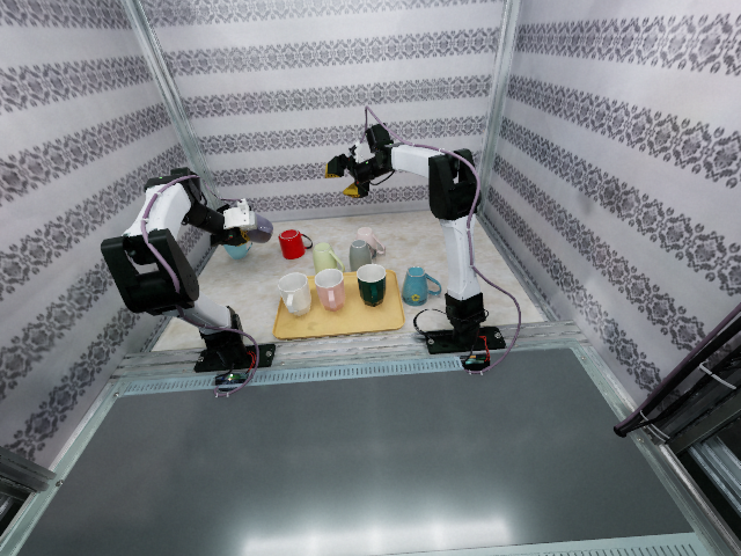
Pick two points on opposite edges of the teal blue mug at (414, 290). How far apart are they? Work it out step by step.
Actual size: about 11.3 cm
Opposite edges: (404, 302), (429, 275)
Apparent size = sqrt((429 - 404)^2 + (302 - 275)^2) = 37 px
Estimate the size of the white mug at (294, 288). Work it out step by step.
Actual size: about 12.5 cm
Opposite edges: (289, 274), (305, 313)
Apparent size = sqrt((305 - 289)^2 + (313 - 274)^2) = 42 px
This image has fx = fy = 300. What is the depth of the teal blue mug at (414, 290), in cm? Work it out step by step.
Depth = focal length * actual size / apparent size = 300 * 11.3 / 37 = 91.6 cm
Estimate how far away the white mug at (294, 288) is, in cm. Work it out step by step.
Depth = focal length * actual size / apparent size = 300 * 12.5 / 42 = 89.3 cm
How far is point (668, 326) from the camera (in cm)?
56.4
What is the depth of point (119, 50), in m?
0.88
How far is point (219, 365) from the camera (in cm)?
77.5
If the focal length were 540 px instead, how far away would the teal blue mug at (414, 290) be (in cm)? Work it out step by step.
Depth = focal length * actual size / apparent size = 540 * 11.3 / 37 = 164.9 cm
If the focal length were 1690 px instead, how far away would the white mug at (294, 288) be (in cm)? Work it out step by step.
Depth = focal length * actual size / apparent size = 1690 * 12.5 / 42 = 503.0 cm
